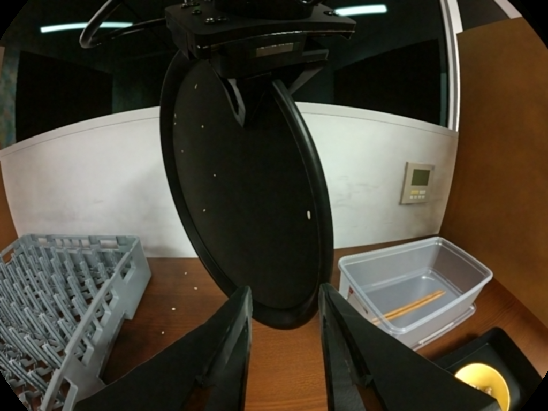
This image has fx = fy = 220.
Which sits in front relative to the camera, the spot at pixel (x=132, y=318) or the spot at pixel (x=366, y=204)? The spot at pixel (x=132, y=318).
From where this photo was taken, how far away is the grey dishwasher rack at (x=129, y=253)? About 368 millimeters.
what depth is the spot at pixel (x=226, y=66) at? About 86 millimeters.
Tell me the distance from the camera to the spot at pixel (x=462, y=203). About 550 millimeters.
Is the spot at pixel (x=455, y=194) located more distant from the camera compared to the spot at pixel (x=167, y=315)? Yes.
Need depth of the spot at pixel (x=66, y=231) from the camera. About 461 millimeters.
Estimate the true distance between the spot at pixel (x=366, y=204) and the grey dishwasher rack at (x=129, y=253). About 590 millimeters.
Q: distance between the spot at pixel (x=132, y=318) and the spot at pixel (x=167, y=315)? About 75 millimeters.
